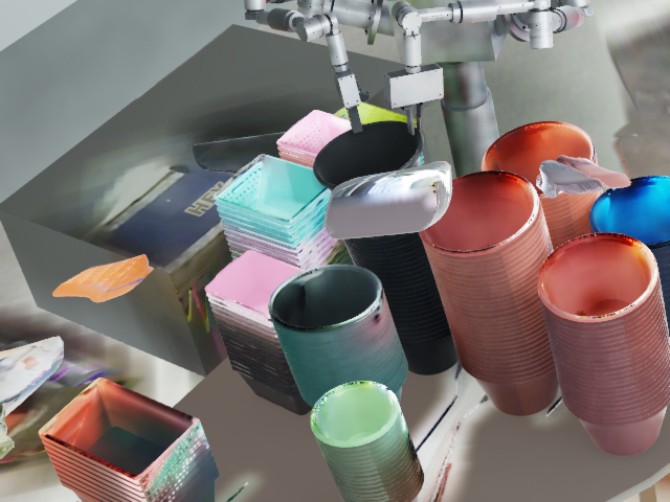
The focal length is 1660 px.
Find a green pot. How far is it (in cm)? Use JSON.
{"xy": [376, 403], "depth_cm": 409.5}
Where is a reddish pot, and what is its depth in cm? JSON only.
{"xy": [481, 218], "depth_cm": 427.9}
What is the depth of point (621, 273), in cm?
411.2
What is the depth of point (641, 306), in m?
3.902
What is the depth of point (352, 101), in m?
4.338
